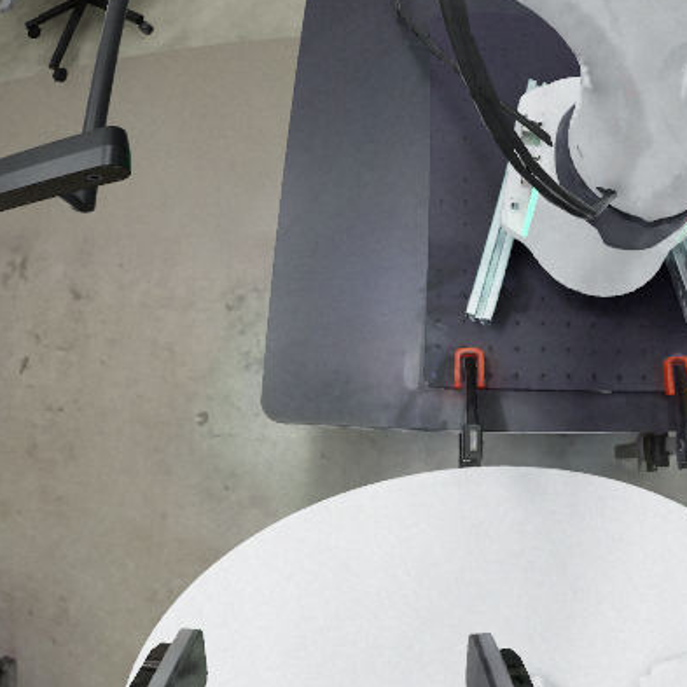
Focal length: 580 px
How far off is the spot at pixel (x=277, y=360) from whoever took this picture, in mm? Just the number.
587
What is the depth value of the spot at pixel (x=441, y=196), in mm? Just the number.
578
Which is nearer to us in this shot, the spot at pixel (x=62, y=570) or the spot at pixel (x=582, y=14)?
spot at pixel (x=582, y=14)
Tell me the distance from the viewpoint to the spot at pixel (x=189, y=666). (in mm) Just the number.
143
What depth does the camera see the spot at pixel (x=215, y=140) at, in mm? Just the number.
1602
